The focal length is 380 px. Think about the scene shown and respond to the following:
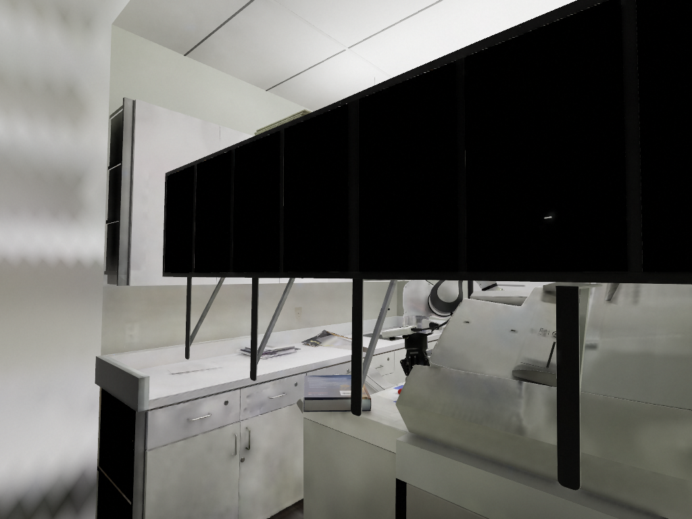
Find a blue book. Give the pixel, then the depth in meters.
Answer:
(332, 387), 1.187 meters

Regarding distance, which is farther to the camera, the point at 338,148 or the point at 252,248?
the point at 252,248

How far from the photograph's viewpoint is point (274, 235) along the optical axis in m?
1.041

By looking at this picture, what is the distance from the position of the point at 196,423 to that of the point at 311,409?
97.1 cm

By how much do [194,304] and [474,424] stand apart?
206.1cm

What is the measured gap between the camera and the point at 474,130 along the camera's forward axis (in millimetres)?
668

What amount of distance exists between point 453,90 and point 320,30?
1.738 meters

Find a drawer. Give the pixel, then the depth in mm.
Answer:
(250,403), 1998 mm

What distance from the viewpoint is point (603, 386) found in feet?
2.190

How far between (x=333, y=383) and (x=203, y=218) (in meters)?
0.706

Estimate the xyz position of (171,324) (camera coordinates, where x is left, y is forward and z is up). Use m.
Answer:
(1.043, 2.303, -0.391)

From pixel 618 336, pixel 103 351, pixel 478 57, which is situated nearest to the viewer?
pixel 478 57

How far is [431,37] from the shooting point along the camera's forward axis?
216.7 centimetres

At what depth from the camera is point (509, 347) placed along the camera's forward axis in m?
0.853

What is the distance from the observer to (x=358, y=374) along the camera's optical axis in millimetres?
830

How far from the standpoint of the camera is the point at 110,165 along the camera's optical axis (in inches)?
80.09

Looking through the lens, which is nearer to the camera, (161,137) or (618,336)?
(618,336)

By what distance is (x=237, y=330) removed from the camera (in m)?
2.631

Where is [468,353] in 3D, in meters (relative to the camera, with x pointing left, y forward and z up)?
(-0.278, 0.872, -0.214)
